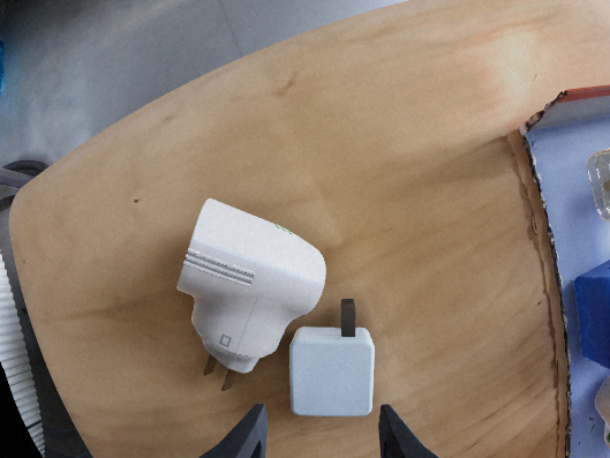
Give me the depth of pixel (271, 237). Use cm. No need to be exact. 13 cm.
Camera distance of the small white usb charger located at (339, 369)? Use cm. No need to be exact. The depth is 13 cm.
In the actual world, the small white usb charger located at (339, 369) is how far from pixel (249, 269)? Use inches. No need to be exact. About 2 in.
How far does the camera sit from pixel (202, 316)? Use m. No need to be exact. 0.13 m.
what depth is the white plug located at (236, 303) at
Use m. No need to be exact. I'd say 0.12 m.
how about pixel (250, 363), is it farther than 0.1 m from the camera Yes.
